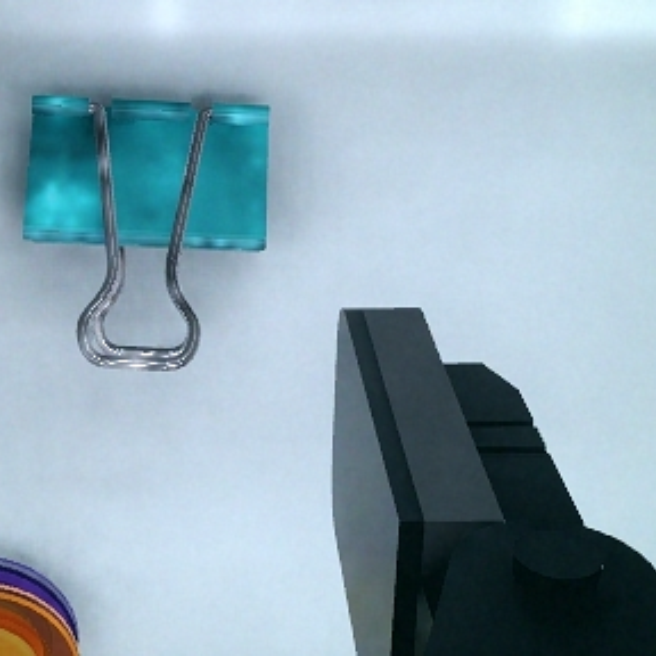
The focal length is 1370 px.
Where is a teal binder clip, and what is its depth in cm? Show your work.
Location: (160, 146)
Endpoints: (22, 229), (266, 240)
Span in the image = sqrt((266 - 22)**2 + (240 - 229)**2) = 244 px
True span ~ 3.2 cm
Distance from the camera = focal length * true span / span in the image = 1370 * 3.2 / 244 = 18.0 cm
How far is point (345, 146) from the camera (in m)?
0.190
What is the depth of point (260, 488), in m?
0.212
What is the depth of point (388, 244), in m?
0.196
